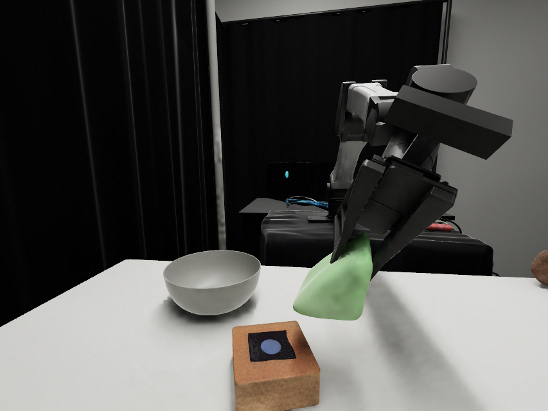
* **the grey bowl at <230, 286> / the green block at <341, 289> distance (inches):** 7.4
* **lens-to-green block at <341, 289> distance (inches):** 9.7
* **the grey bowl at <230, 286> distance to camera (inches):** 14.8
* **farther from viewpoint point <96, 38> vs point <409, 96>:** point <96, 38>
* **closest to lens, point <354, 158> or the orange block at <281, 366>:** orange block at <281, 366>
* **point <437, 261> to the orange block at <281, 366> straight line (inches):** 21.9
* **closer one (point <127, 332>, point <11, 160>):** point <127, 332>
* **measured distance point <354, 158> to point <409, 96> (inches):** 18.5
